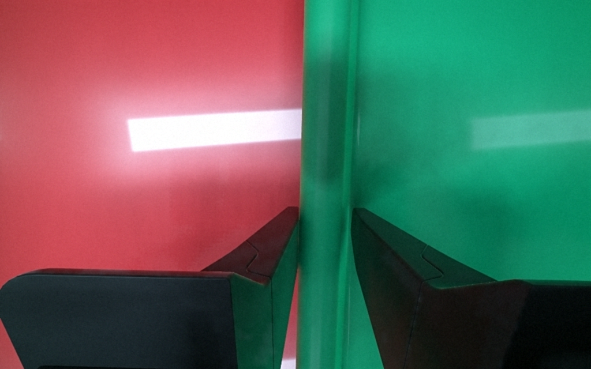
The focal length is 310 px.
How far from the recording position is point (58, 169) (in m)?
0.147

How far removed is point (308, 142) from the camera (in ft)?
0.298

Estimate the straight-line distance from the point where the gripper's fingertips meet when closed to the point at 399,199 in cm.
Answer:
3.3

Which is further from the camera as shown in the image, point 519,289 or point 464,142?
point 464,142

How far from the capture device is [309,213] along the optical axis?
0.307 feet

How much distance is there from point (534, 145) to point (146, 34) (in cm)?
17.4

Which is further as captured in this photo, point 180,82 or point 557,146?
point 180,82

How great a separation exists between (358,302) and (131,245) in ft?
0.377

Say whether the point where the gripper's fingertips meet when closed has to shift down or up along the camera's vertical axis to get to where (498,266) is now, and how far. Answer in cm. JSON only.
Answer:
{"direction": "down", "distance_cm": 2.1}

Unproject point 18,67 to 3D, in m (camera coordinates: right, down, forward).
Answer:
(-0.126, -0.053, 0.139)

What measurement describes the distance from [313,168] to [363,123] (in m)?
0.035

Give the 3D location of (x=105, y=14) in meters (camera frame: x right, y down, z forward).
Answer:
(-0.086, -0.077, 0.139)

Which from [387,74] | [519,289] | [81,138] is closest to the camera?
[519,289]

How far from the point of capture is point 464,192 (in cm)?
12.2

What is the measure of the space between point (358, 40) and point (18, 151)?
161mm

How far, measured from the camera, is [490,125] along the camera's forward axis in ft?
0.390

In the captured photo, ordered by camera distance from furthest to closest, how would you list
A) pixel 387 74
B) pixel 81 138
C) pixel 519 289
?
pixel 81 138 > pixel 387 74 > pixel 519 289

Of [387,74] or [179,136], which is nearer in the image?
[387,74]

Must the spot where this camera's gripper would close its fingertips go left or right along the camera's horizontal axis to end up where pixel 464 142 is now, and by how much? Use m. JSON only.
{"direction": "right", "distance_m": 0.056}

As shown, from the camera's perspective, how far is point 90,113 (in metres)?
0.145

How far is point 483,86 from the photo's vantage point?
0.381 ft

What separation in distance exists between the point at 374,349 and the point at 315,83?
110mm

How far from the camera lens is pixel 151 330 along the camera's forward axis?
0.038 metres

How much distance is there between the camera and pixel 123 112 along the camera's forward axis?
14.6cm

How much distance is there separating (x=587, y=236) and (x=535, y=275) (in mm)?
28

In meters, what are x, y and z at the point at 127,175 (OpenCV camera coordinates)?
(-0.083, -0.004, 0.151)

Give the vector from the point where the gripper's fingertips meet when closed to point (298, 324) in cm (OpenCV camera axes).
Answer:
(-0.8, 3.4, -0.8)
